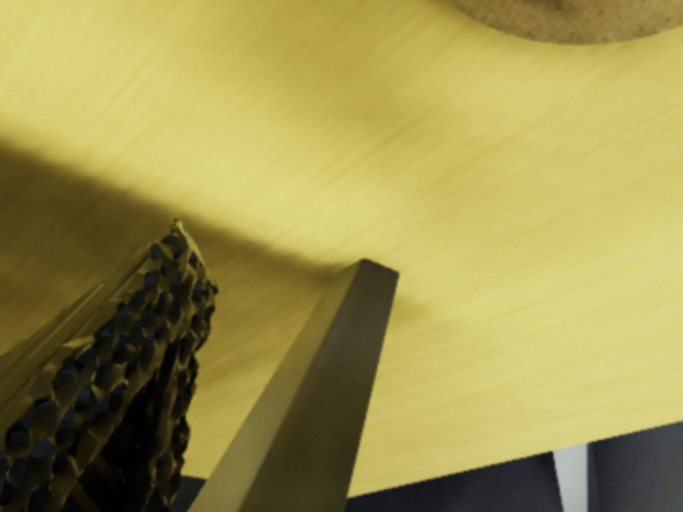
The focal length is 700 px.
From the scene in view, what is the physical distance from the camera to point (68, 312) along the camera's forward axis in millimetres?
89

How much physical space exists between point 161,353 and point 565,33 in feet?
0.434

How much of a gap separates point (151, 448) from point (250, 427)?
18.7 cm

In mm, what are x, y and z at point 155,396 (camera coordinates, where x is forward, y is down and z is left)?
(103, 19, 25)

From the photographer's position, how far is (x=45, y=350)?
0.082 metres

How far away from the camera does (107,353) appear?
3.38 inches

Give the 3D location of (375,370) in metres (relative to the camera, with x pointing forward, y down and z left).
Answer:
(0.294, 0.046, -0.015)

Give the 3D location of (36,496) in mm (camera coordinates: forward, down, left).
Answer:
(76, 23, 29)

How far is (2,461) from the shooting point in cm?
6.9

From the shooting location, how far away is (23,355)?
81mm

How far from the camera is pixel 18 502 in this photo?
0.236 ft

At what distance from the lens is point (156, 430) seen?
101mm

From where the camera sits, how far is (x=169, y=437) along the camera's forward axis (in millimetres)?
105

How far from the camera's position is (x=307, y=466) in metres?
0.266

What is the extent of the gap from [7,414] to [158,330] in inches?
1.18
